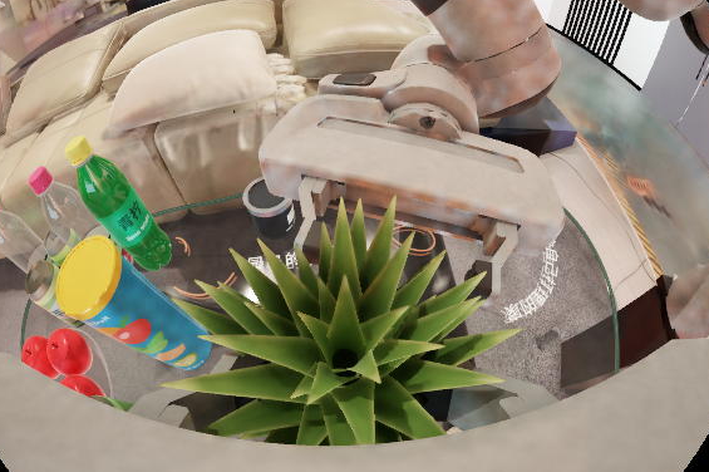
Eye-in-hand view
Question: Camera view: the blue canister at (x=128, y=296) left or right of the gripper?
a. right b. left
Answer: b

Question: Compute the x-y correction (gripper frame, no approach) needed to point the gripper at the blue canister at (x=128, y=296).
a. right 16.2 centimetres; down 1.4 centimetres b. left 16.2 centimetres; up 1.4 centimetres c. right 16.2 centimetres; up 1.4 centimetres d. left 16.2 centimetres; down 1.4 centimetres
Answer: d

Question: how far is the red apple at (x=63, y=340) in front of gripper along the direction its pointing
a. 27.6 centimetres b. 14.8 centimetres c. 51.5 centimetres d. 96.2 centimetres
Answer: b

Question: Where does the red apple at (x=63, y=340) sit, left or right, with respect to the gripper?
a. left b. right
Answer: a

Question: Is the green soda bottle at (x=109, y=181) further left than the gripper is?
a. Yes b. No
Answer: a

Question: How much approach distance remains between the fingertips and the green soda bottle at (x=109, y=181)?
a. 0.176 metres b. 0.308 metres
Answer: a

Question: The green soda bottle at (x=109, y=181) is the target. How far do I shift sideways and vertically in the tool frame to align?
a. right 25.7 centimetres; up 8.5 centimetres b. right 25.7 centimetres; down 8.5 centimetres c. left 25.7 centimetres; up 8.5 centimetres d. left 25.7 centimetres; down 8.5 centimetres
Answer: c

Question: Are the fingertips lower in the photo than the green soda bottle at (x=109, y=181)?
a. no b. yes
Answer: b

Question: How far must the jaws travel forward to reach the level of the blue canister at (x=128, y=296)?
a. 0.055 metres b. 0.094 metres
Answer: b

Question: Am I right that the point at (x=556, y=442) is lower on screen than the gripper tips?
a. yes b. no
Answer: a

